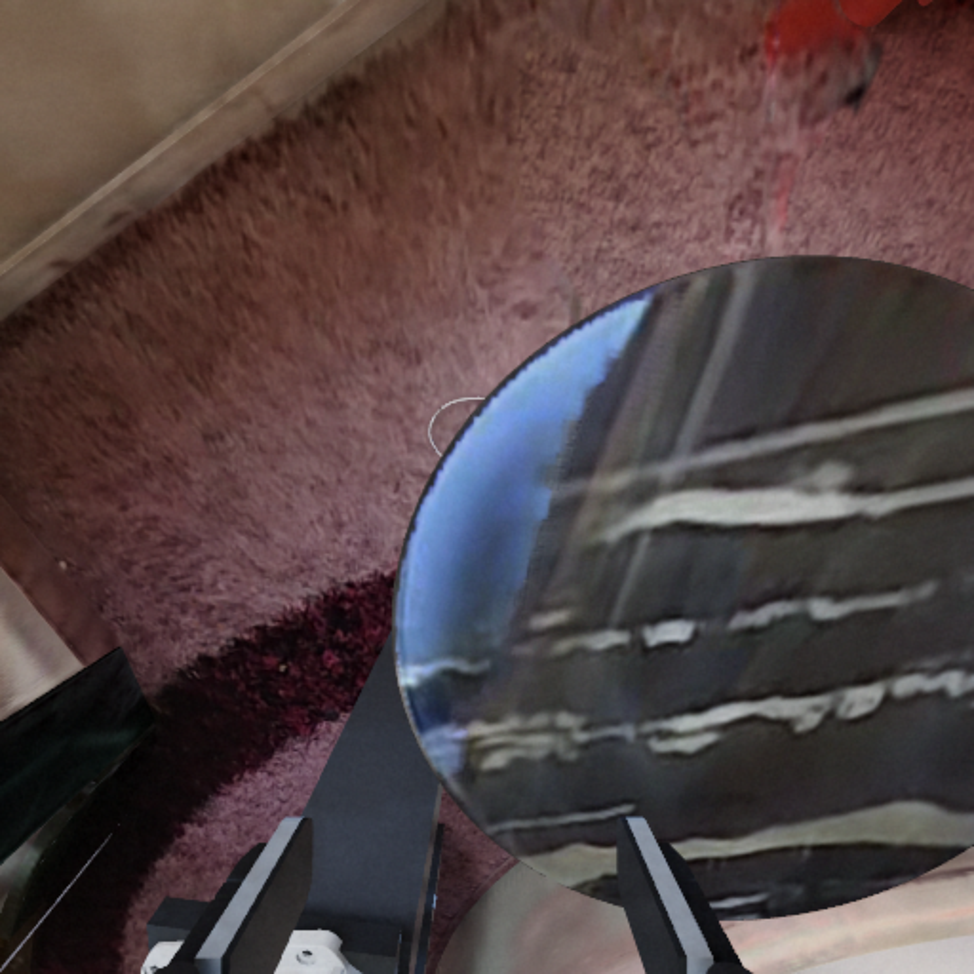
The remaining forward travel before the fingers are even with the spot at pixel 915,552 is 14 cm.
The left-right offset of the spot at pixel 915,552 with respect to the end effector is 28 cm to the right.
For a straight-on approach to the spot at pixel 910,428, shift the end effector 26 cm to the right and 14 cm up.
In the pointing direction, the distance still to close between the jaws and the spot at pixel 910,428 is 13 cm.
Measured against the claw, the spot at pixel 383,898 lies left.
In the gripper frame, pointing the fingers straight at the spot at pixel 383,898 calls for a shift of 9 cm to the left and 27 cm down.
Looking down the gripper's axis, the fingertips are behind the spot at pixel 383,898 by 26 cm.
